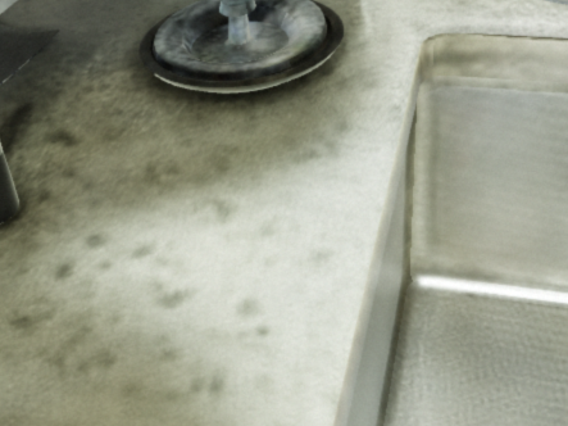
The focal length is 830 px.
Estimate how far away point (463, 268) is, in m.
0.433
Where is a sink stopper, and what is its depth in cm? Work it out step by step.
Location: (284, 36)
Endpoints: (141, 41), (340, 41)
Span in pixels = 340 - 141 = 199 px
Physical span ~ 8.1 cm
Distance = focal length * physical span / span in pixels = 830 * 8.1 / 199 = 33.8 cm
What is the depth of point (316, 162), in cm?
28.2
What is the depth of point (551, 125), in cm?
36.7
